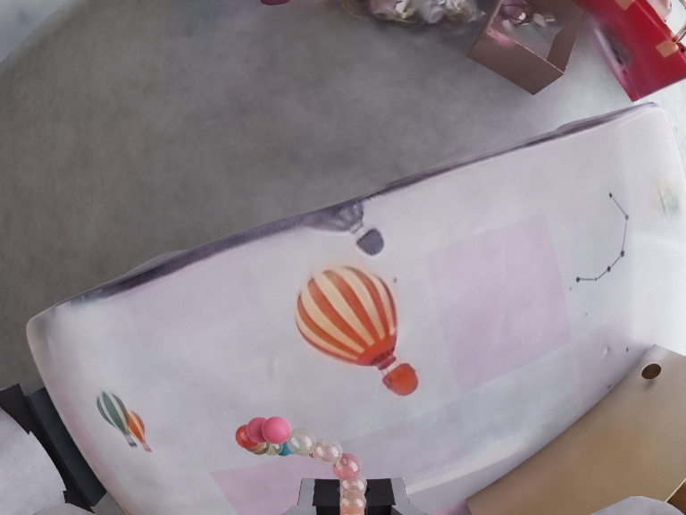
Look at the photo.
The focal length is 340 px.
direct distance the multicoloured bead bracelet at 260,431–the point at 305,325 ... 4 in
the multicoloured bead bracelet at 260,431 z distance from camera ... 4 in
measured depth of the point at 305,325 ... 8 in
